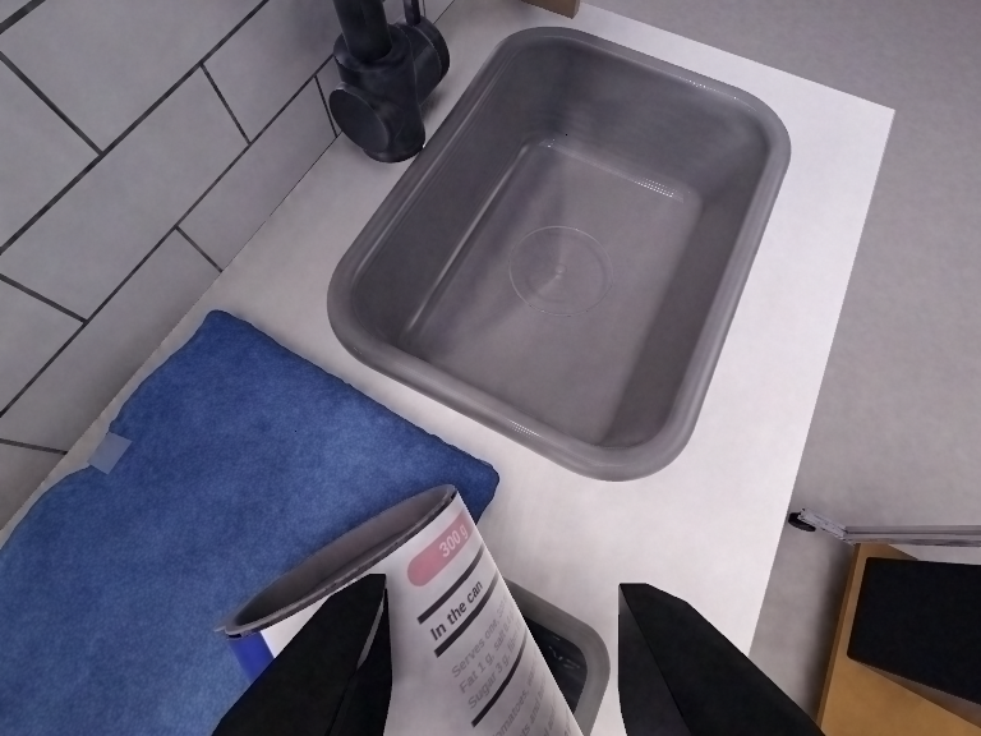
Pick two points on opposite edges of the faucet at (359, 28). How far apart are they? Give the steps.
Real span ≈ 1.9 cm
Edges: (342, 33), (386, 22)
Apparent span = sqrt((386 - 342)^2 + (33 - 22)^2) = 45 px
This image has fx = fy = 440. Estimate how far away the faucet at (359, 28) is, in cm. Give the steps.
Distance from the camera = focal length * real span / apparent span = 440 * 1.9 / 45 = 18.6 cm
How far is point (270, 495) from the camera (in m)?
0.166
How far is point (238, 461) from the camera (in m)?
0.170
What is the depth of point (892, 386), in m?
0.924
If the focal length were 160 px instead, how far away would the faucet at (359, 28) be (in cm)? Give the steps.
Distance from the camera = focal length * real span / apparent span = 160 * 1.9 / 45 = 6.8 cm
